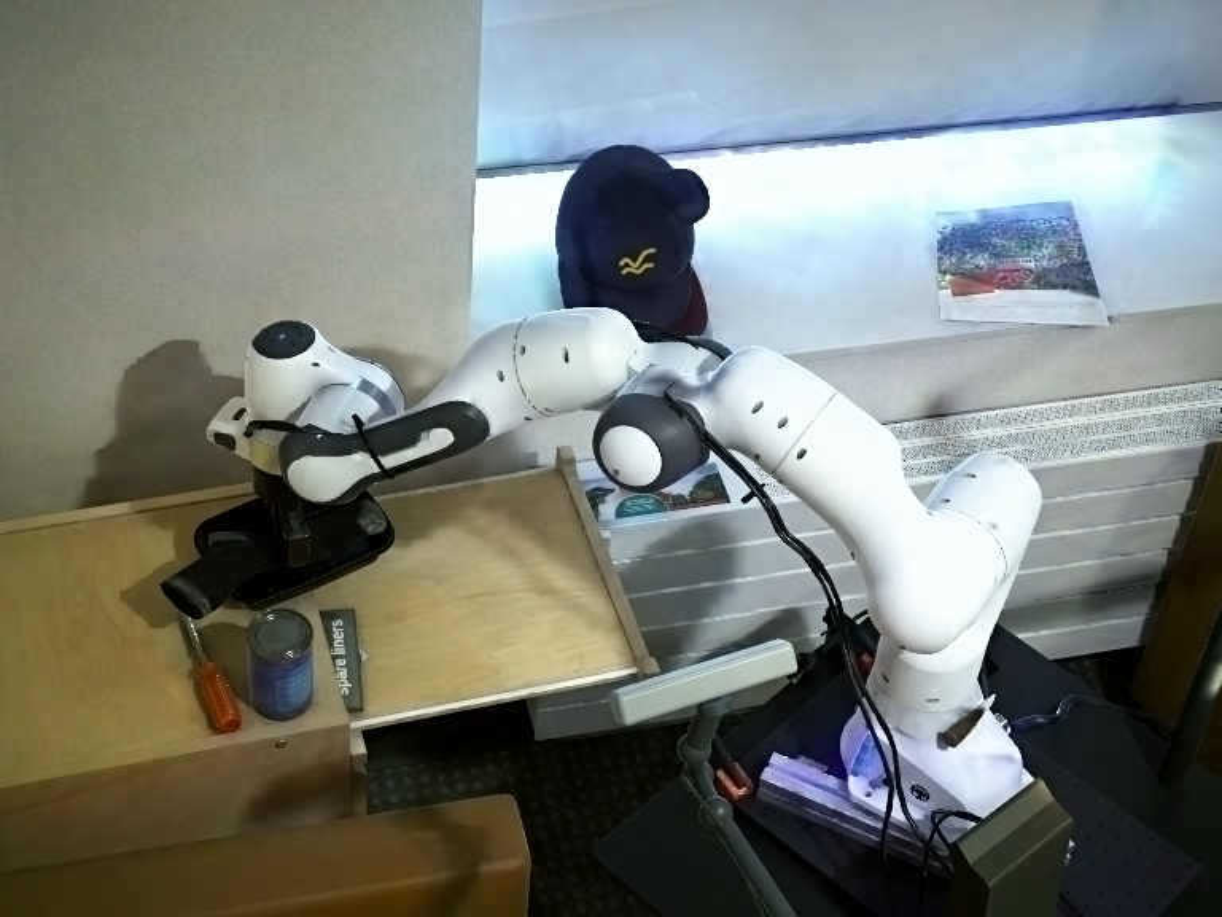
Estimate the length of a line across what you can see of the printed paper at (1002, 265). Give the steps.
Physical size ≈ 21.8 cm
Edge pixels: (937, 268), (1089, 263)
Size in pixels = sqrt((1089 - 937)^2 + (268 - 263)^2) = 152 px
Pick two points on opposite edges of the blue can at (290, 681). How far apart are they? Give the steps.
Physical size ≈ 7.3 cm
Edge pixels: (248, 683), (313, 681)
Size in pixels = sqrt((313 - 248)^2 + (683 - 681)^2) = 65 px
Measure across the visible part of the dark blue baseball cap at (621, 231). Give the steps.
Physical size ≈ 18.5 cm
Edge pixels: (557, 217), (693, 247)
Size in pixels = sqrt((693 - 557)^2 + (247 - 217)^2) = 139 px
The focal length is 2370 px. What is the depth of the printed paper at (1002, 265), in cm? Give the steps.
Depth = focal length * physical size / size in pixels = 2370 * 21.8 / 152 = 339.9 cm
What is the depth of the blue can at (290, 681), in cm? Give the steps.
Depth = focal length * physical size / size in pixels = 2370 * 7.3 / 65 = 266.2 cm
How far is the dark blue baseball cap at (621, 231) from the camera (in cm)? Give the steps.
Depth = focal length * physical size / size in pixels = 2370 * 18.5 / 139 = 315.4 cm
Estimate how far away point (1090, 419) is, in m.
3.325
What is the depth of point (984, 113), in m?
3.416
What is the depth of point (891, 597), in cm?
230.7
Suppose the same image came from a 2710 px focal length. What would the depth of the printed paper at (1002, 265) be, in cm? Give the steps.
Depth = focal length * physical size / size in pixels = 2710 * 21.8 / 152 = 388.7 cm
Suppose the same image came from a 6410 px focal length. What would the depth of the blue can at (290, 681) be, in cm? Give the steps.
Depth = focal length * physical size / size in pixels = 6410 * 7.3 / 65 = 719.9 cm
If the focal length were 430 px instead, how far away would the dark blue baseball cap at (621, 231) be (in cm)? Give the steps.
Depth = focal length * physical size / size in pixels = 430 * 18.5 / 139 = 57.2 cm
